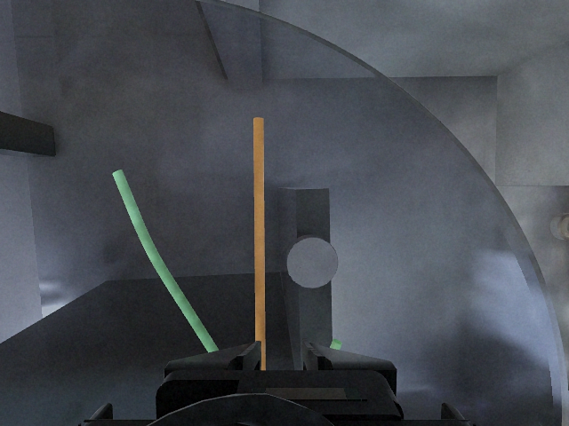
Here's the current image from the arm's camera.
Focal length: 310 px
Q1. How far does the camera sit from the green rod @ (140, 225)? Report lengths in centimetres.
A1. 18.5

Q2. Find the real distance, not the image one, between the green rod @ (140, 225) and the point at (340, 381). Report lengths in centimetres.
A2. 14.4

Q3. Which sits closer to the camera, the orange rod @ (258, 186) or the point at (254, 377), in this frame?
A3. point at (254, 377)

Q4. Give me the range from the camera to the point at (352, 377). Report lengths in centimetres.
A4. 9.5

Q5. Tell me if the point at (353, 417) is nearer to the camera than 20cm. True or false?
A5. true

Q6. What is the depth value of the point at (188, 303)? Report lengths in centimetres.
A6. 19.2

